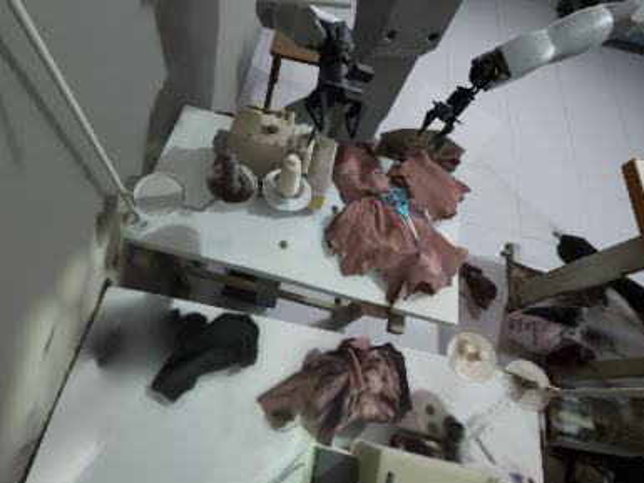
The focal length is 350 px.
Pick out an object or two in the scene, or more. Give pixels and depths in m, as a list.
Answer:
- black fabric (235,341): 0.823 m
- crumpled brown scrap (474,279): 1.899 m
- thread stand (171,193): 0.754 m

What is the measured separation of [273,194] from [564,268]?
4.918ft

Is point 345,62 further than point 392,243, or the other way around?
point 392,243

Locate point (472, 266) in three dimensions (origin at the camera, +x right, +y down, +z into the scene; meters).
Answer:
(0.788, 0.133, 1.957)

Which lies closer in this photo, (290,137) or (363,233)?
(290,137)

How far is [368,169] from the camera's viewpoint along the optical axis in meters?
1.123

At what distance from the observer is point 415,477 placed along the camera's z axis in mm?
637

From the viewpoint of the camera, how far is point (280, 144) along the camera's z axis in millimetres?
863

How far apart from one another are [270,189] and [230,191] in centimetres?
9.8

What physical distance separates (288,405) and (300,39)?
0.882m

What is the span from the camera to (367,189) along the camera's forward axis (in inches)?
42.72

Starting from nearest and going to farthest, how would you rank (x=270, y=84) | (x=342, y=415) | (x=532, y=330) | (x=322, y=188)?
(x=342, y=415), (x=322, y=188), (x=532, y=330), (x=270, y=84)

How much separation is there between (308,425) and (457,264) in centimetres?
60.5

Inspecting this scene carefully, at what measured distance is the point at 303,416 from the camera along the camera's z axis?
2.628 feet

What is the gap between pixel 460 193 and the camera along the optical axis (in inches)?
45.44

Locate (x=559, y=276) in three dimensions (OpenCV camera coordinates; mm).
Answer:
(1053, 157, 1698)

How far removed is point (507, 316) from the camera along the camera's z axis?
188.1 centimetres

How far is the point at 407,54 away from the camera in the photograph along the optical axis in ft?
3.482
